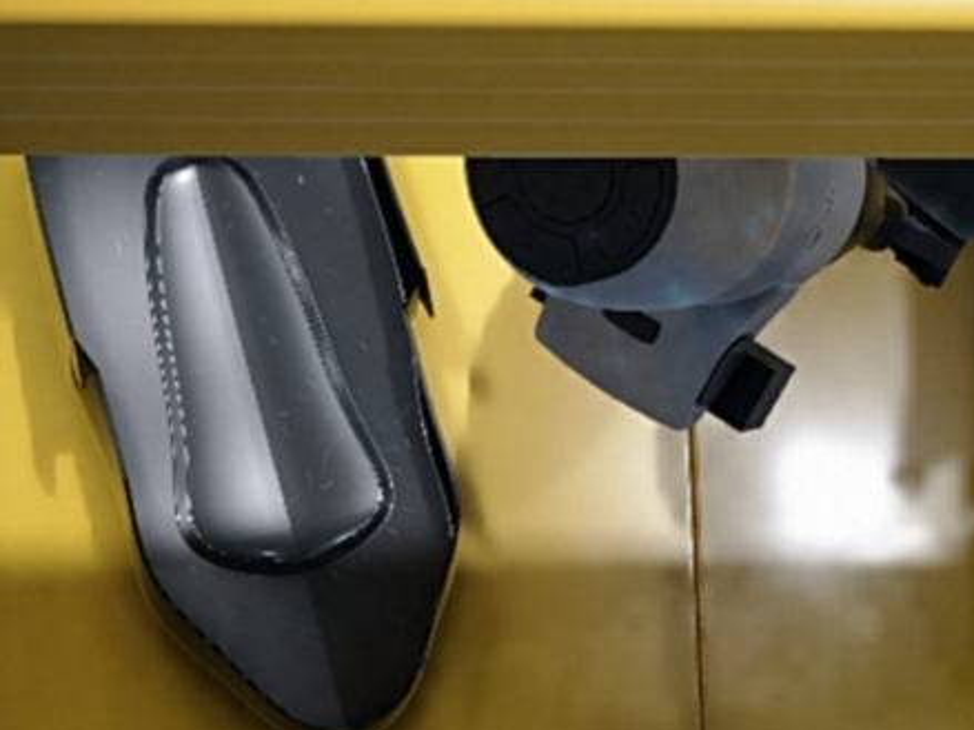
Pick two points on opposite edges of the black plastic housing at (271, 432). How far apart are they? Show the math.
True size ≈ 13.2 cm
Edges: (106, 466), (432, 401)
Size in the image = sqrt((432 - 106)^2 + (466 - 401)^2) = 332 px
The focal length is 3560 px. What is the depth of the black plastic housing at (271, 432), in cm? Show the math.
Distance from the camera = focal length * true size / size in the image = 3560 * 13.2 / 332 = 141.5 cm
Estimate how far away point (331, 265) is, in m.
1.47
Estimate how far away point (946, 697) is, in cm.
141.8
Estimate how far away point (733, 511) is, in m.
1.44
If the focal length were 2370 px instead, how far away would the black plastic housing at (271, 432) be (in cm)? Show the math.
Distance from the camera = focal length * true size / size in the image = 2370 * 13.2 / 332 = 94.2 cm
